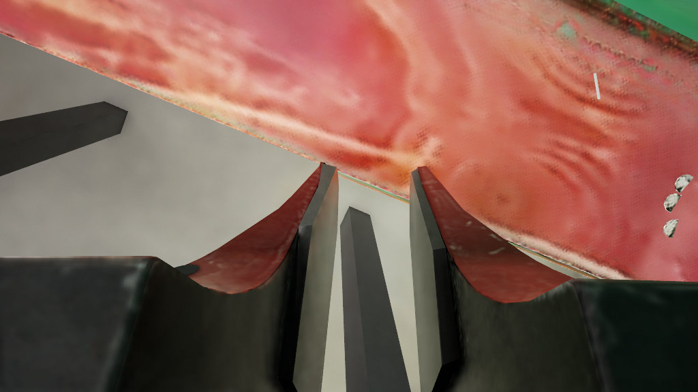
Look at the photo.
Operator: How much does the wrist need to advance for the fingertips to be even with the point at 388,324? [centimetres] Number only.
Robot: 8.1
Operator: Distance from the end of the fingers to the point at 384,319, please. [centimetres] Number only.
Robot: 43.6
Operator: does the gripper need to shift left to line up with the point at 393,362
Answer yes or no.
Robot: no
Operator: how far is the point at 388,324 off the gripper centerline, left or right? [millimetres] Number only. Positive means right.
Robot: +33
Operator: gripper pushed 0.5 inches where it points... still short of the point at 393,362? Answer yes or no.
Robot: yes
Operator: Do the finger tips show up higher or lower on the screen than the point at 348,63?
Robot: lower
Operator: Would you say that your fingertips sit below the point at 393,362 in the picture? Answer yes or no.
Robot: no
